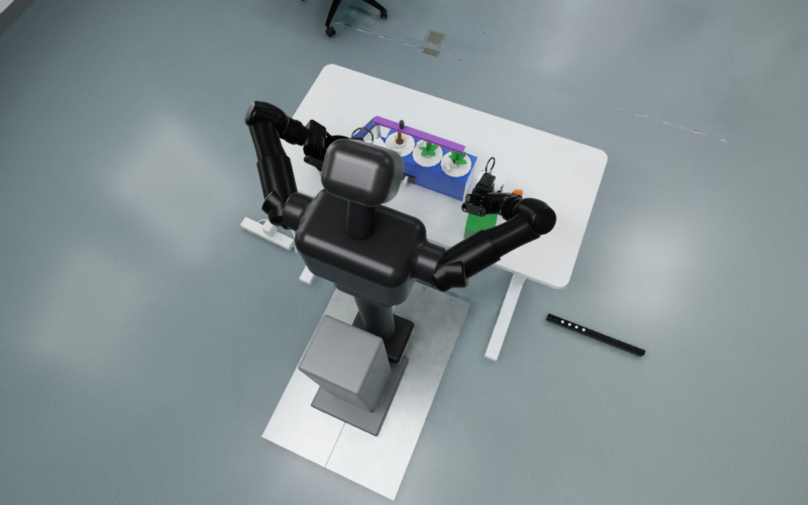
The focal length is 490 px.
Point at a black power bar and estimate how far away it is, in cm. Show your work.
Pixel: (556, 321)
Opposite edges: (546, 316), (644, 354)
Apparent size = sqrt((644 - 546)**2 + (354 - 316)**2) = 105 px
Physical size ~ 46.3 cm
Depth = focal length * physical size / apparent size = 490 * 46.3 / 105 = 216.1 cm
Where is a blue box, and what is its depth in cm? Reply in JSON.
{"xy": [458, 187], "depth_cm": 170.1}
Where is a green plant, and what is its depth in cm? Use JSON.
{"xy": [432, 152], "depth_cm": 166.4}
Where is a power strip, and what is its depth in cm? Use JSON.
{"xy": [271, 236], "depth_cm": 249.7}
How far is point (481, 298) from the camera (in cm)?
240.1
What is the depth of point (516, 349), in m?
2.299
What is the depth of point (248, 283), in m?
2.456
